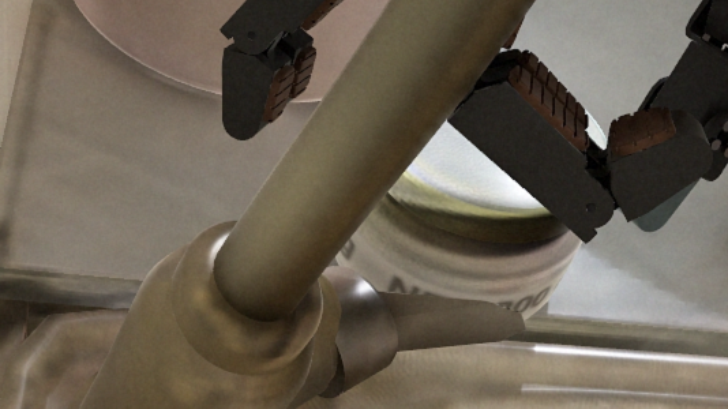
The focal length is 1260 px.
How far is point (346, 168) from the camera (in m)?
0.257
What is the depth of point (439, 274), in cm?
39.1
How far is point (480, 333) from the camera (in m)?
0.355
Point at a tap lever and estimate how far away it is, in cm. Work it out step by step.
Position in the image: (401, 323)
Opposite edges: (338, 332), (502, 339)
Size in pixels = √((502 − 338)² + (339 − 332)²) = 164 px
Physical size ≈ 4.7 cm
Depth = focal length × physical size / size in pixels = 1260 × 4.7 / 164 = 36.1 cm
